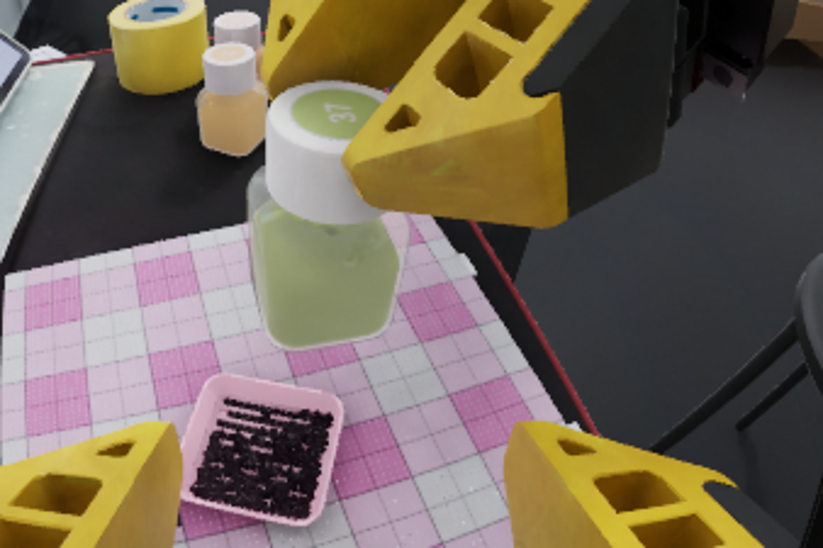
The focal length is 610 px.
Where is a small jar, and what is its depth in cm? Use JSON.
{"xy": [293, 259], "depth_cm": 12.1}
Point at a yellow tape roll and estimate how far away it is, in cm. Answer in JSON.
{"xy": [176, 45], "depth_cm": 37.2}
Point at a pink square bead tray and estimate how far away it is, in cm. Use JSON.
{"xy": [220, 393], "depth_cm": 22.0}
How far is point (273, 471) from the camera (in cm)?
19.3
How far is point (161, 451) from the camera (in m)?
0.092
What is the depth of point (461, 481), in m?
0.199
